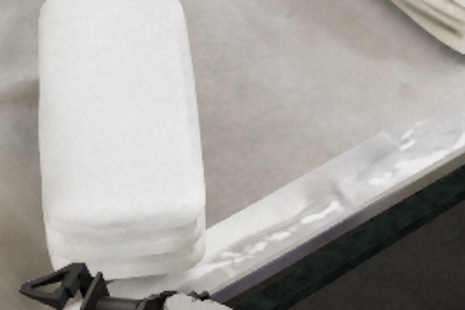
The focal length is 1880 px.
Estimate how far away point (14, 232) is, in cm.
272.1
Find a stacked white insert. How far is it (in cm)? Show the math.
Location: (122, 98)
Endpoints: (38, 119), (196, 104)
Span in pixels = √((196 - 38)² + (119 - 104)²) = 159 px
Physical span ≈ 22.6 cm
Depth = focal length · physical span / span in pixels = 1880 · 22.6 / 159 = 267.2 cm
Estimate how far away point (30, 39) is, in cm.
299.7
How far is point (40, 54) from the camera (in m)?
2.753
